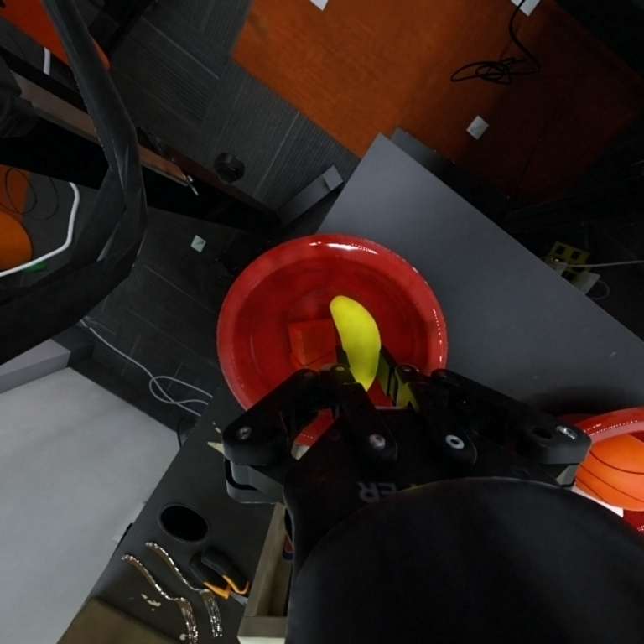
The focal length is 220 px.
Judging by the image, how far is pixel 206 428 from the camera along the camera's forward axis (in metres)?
0.265

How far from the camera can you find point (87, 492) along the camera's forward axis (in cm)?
80.1

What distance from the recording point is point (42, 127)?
18.5 centimetres

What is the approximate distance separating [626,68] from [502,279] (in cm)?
115.3

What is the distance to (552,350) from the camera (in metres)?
0.198

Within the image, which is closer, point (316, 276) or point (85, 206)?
point (316, 276)

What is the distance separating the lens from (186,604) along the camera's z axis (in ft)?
1.226

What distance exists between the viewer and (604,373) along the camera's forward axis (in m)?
0.199

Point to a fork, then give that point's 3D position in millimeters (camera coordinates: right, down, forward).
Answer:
(206,593), at (-191, 449, 361)

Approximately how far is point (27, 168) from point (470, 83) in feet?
3.622

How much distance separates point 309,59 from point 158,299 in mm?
1121

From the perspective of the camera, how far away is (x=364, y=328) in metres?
0.147

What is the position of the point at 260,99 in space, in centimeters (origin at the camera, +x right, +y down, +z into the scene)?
(-22.1, -79.8, 78.0)

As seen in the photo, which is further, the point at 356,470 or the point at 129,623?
the point at 129,623

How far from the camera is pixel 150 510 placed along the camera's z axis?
319 mm

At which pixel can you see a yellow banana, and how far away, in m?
(358, 348), 0.150 m

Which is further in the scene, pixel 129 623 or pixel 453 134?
pixel 453 134

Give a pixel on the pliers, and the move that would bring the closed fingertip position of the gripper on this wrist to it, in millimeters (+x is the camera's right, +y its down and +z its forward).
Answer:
(214, 573), offset (-196, 361, 164)

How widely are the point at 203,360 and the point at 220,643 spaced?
3.004 feet

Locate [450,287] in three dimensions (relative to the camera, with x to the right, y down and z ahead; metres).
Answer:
(0.114, -0.031, 0.192)
